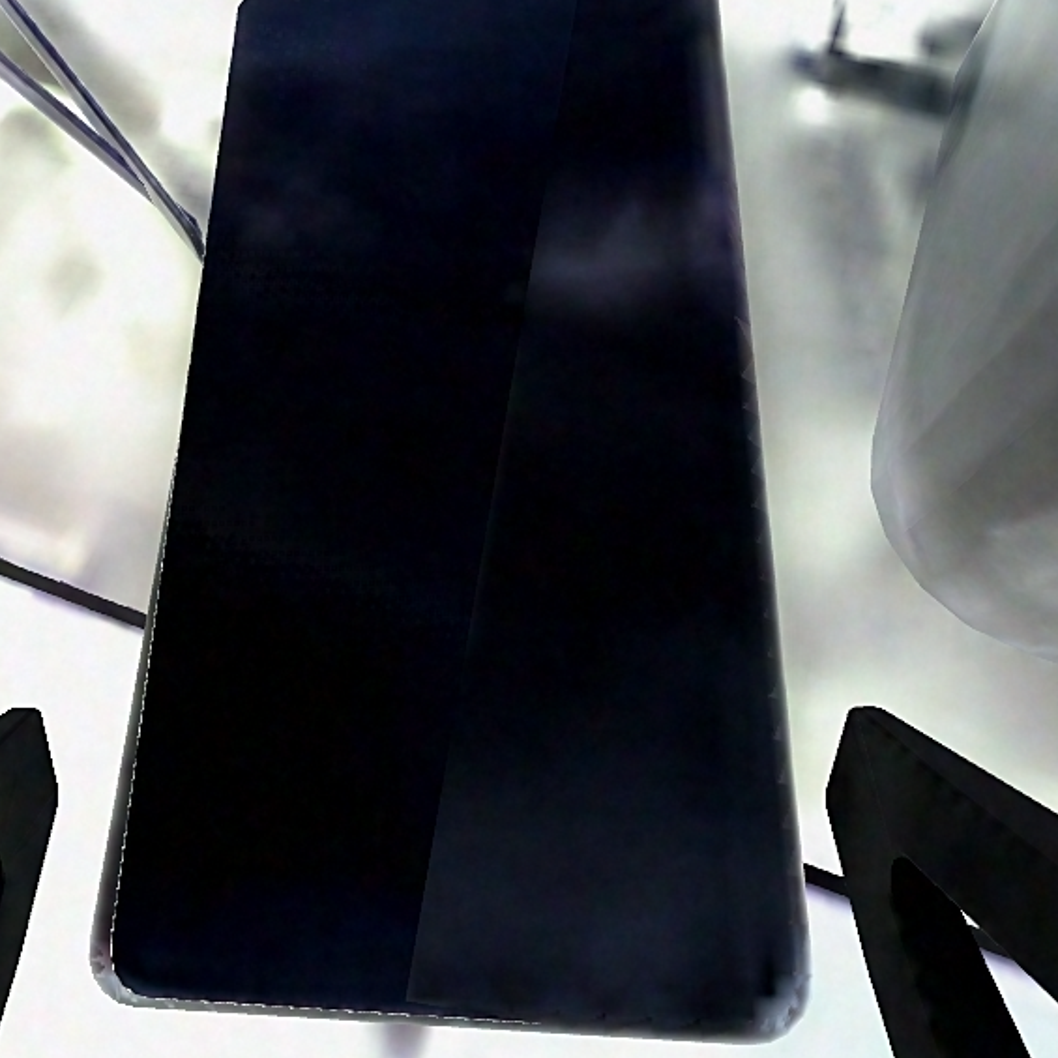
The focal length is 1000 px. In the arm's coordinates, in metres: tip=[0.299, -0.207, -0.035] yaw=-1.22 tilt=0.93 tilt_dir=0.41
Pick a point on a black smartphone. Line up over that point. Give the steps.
Black smartphone: at (502, 628)
Where the gripper would land: (444, 775)
Offset right in the image ~ 0.008 m
Offset up in the image ~ 0.018 m
Image right, in the arm's axes = (cos(yaw), sin(yaw)) = (cos(-1.22), sin(-1.22)) = (0.344, -0.939)
Image up, in the arm's axes = (-sin(yaw), cos(yaw)) = (0.939, 0.344)
Move = offset right * image right + offset up * image up = 0.008 * (0.344, -0.939) + 0.018 * (0.939, 0.344) = (0.020, -0.001) m
New position = tip + move = (0.299, -0.207) + (0.020, -0.001) = (0.319, -0.208) m
Length of the move = sqrt(0.020**2 + (-0.001)**2) = 0.02002 m
Already lined up (within 0.02 m)? 0.02002 >= 0.02, so no
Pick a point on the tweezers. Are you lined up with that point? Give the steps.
Tweezers: at (111, 146)
Where the gripper would land: (444, 775)
Offset right in the image ~ -0.060 m
Offset up in the image ~ 0.108 m
Image right, in the arm's axes = (cos(yaw), sin(yaw)) = (cos(-1.22), sin(-1.22)) = (0.344, -0.939)
Image up, in the arm's axes = (-sin(yaw), cos(yaw)) = (0.939, 0.344)
Move = offset right * image right + offset up * image up = -0.060 * (0.344, -0.939) + 0.108 * (0.939, 0.344) = (0.081, 0.093) m
New position = tip + move = (0.299, -0.207) + (0.081, 0.093) = (0.380, -0.114) m
Length of the move = sqrt(0.081**2 + 0.093**2) = 0.123 m
Lined up (within 0.02 m)? 0.123 >= 0.02, so no
